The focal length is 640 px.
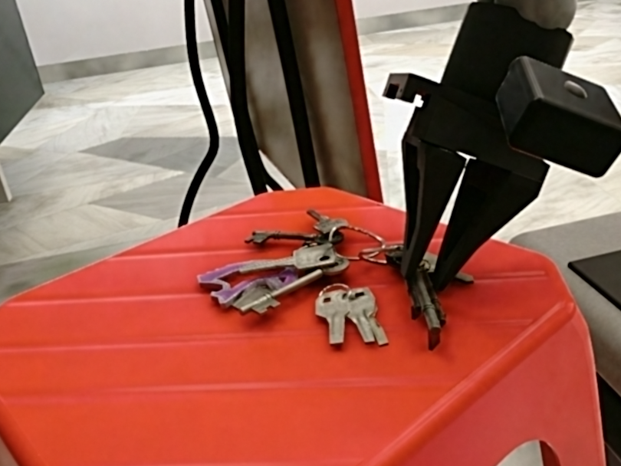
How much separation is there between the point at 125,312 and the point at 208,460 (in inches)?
5.54

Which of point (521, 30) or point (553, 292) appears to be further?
point (553, 292)

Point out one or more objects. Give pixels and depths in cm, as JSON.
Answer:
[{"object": "keys", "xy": [418, 296], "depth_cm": 32.5}]

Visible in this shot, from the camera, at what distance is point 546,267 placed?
357mm

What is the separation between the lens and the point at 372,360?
1.001 feet

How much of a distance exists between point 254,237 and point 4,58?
1685 mm

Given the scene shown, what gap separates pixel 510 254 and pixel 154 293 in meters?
0.215

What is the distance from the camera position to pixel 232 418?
284 mm

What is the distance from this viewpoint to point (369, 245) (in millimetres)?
412

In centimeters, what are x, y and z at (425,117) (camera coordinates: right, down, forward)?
(5.4, -5.4, 29.7)

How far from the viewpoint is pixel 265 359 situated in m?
0.319

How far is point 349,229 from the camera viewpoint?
17.20 inches

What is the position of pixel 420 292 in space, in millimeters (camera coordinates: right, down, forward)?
(56, 30, 326)

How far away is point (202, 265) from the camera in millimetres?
419

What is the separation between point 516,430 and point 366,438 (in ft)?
0.310

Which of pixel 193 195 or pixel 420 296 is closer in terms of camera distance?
pixel 420 296

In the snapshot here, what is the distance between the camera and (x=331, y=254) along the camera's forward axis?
1.250 ft
